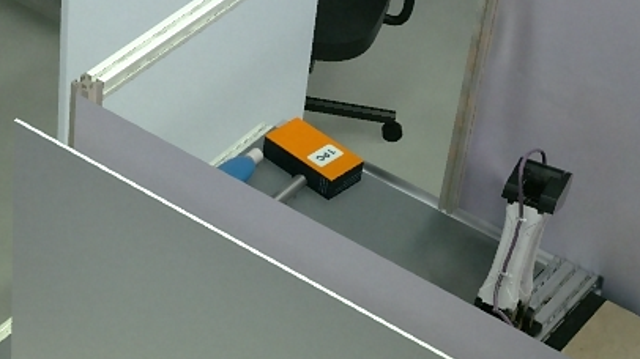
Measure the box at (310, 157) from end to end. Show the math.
Actual span ≈ 19.5 cm
Edge pixels: (271, 130), (352, 185)
Span in pixels = √((352 - 271)² + (185 - 130)²) = 98 px
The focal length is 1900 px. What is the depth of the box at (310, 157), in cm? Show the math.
Depth = focal length · actual span / span in pixels = 1900 · 19.5 / 98 = 378.1 cm
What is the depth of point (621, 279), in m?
3.56
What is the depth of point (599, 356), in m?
3.42
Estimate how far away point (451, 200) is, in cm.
367.8
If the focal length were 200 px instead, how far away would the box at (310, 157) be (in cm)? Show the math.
Depth = focal length · actual span / span in pixels = 200 · 19.5 / 98 = 39.8 cm
